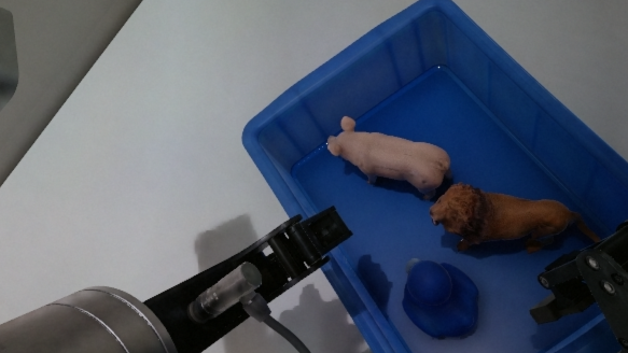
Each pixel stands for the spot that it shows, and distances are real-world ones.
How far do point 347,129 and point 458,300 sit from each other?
14.2cm

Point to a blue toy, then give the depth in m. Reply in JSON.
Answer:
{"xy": [454, 310], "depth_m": 0.337}

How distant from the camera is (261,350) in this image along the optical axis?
0.394 m

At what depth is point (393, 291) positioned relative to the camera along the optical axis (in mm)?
379

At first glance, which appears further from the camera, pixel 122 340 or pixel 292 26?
pixel 292 26

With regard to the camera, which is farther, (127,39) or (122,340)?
(127,39)

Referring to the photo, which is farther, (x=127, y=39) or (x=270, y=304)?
(x=127, y=39)

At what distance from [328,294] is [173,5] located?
1.184 ft

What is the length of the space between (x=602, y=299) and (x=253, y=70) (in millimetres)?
374

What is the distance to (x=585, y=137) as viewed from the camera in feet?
1.019

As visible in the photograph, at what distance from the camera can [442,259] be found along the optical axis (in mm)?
377

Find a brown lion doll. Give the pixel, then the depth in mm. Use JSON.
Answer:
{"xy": [489, 210], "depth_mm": 320}

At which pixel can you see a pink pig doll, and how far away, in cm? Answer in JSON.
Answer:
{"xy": [391, 154], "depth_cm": 37.0}

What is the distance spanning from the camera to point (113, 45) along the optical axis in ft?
1.896

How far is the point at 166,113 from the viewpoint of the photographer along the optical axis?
0.516 meters

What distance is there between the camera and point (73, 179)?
0.518 meters

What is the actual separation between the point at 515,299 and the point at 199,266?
9.51 inches

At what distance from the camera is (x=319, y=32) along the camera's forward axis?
49.9 centimetres

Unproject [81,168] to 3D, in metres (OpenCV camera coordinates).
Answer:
(-0.226, -0.008, 0.521)

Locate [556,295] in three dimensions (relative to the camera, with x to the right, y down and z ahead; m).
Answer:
(0.108, 0.053, 0.239)
